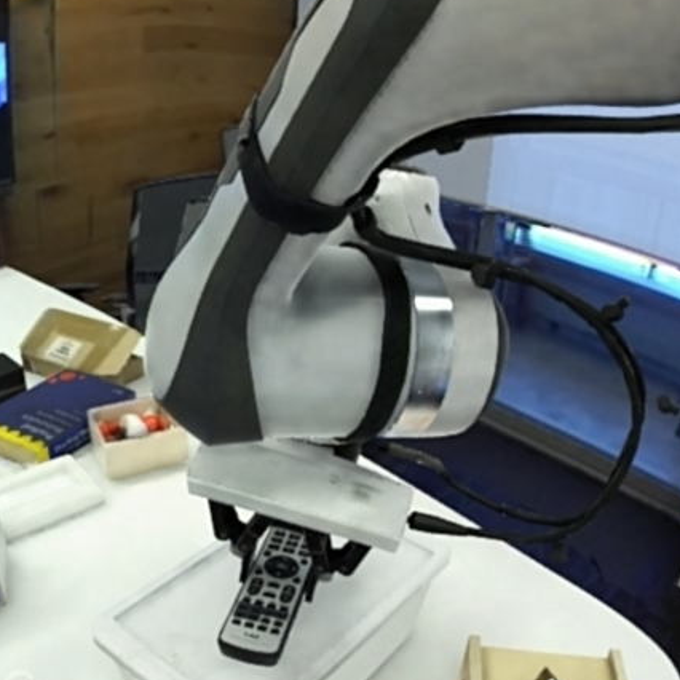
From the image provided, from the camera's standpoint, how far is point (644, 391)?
354 millimetres

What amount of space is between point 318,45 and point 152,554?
29.70 inches

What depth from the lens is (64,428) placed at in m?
1.047

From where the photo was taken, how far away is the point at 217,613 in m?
0.579

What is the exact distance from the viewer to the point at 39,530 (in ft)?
2.831

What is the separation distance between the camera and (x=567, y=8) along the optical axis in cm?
17.5

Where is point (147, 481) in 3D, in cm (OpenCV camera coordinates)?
(-28.8, 20.3, 99.1)

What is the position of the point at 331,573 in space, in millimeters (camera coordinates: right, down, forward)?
(-7, 185, 528)

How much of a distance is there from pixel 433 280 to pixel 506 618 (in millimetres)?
571

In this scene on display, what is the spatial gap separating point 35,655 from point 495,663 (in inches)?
19.45

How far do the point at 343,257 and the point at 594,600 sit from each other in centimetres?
66.9

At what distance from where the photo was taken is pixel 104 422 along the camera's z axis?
108.5cm

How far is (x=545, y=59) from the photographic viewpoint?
0.616 feet

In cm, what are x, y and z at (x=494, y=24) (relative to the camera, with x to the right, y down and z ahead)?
(4.2, -9.2, 18.2)

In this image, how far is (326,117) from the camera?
0.209 m

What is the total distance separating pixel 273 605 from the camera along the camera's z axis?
51.1 centimetres

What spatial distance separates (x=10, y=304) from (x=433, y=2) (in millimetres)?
1865
